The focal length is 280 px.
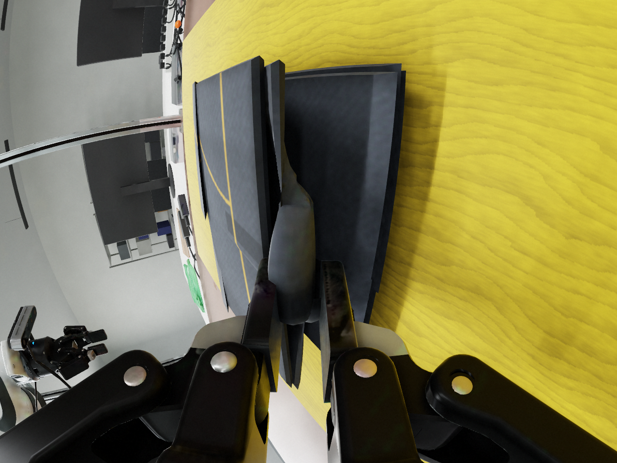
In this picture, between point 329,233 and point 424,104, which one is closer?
point 424,104

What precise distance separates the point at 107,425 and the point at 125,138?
5.018 feet

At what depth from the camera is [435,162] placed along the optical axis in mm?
77

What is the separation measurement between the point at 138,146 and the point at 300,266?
151.7 centimetres

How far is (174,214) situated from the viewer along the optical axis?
1.607 meters

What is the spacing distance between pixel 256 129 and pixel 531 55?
7.8 cm

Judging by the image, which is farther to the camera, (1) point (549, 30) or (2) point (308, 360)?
(2) point (308, 360)

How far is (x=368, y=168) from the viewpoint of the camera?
7.9cm

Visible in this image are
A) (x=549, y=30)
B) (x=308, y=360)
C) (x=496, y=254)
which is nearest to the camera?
(x=549, y=30)

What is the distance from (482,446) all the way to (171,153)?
1169mm

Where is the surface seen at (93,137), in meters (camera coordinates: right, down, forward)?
(-0.660, -0.288, 0.637)

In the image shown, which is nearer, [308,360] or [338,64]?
[338,64]

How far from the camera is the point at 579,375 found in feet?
0.143

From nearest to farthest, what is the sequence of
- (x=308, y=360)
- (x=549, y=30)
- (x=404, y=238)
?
(x=549, y=30)
(x=404, y=238)
(x=308, y=360)

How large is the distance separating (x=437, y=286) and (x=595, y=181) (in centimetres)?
6.1

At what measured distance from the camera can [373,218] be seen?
84 millimetres

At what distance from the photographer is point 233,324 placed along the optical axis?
63mm

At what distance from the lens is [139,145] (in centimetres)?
121.7

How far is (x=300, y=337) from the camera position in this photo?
11.7 centimetres

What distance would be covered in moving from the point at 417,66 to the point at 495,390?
88 mm

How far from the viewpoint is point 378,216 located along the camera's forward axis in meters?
0.083

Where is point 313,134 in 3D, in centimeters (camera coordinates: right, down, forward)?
(0.2, -3.5, 9.5)

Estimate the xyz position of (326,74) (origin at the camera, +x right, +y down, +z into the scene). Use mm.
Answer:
(6, -53, 83)
